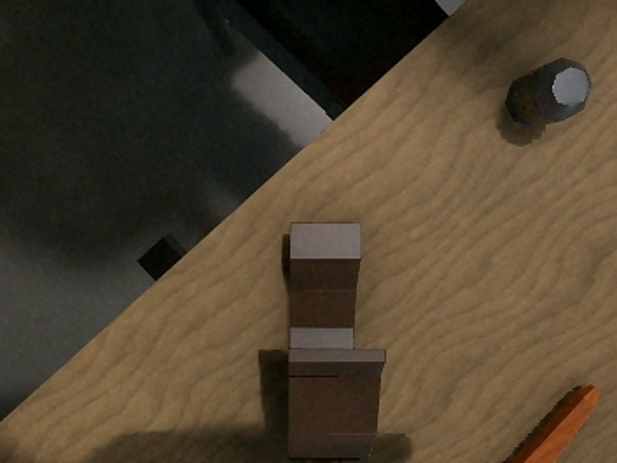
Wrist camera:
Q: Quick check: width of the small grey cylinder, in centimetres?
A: Just about 1.7 cm.
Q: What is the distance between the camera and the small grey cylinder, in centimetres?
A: Close to 15.1 cm.
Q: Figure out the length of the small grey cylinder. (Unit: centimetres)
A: It's 2.7 cm long.
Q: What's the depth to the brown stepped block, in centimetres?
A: Close to 18.5 cm.
